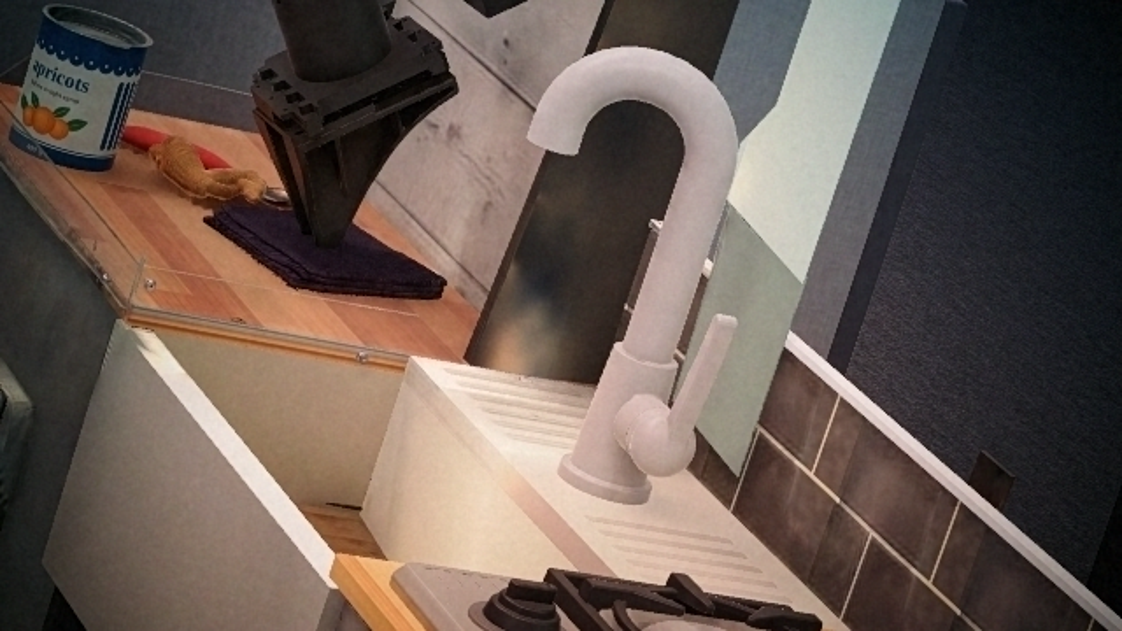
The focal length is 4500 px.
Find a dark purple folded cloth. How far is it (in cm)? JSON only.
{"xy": [363, 272], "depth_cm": 249.3}
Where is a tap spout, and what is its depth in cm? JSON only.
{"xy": [675, 86], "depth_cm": 223.2}
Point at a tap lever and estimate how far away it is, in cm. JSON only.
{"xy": [668, 444], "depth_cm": 223.4}
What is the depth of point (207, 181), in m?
2.56
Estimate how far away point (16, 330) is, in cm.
252.4
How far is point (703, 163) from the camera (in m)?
2.24
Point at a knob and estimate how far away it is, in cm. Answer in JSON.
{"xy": [516, 607], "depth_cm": 199.6}
